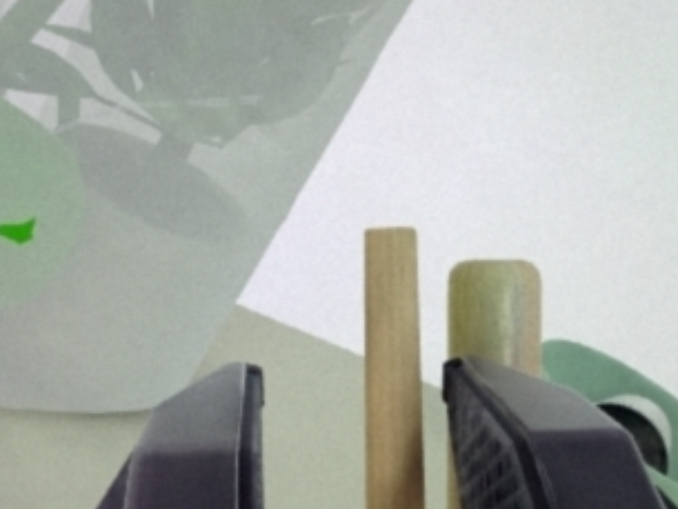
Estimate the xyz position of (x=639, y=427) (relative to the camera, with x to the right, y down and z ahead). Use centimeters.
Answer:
(14.9, 8.6, 57.8)

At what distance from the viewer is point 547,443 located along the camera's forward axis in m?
0.07

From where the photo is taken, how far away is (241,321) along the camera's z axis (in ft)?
1.98

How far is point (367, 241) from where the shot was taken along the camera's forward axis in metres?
0.10

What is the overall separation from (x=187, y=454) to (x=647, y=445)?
1.754ft

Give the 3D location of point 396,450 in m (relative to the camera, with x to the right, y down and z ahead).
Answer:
(0.005, 0.017, 0.102)

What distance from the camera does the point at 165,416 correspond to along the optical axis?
0.08m

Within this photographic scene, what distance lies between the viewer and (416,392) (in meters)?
0.10

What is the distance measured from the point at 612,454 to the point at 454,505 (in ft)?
0.12

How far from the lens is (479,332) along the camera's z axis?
10.7 centimetres

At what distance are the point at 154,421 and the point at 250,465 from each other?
0.035 feet

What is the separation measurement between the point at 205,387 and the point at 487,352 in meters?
0.03

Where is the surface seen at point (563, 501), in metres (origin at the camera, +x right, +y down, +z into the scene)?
(0.014, 0.015, 0.070)

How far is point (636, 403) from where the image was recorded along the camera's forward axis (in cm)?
61.5

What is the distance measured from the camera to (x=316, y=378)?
59.2cm

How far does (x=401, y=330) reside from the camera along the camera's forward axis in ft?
0.34

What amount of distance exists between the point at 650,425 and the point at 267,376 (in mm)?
190

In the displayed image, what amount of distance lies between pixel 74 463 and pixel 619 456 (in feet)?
1.23
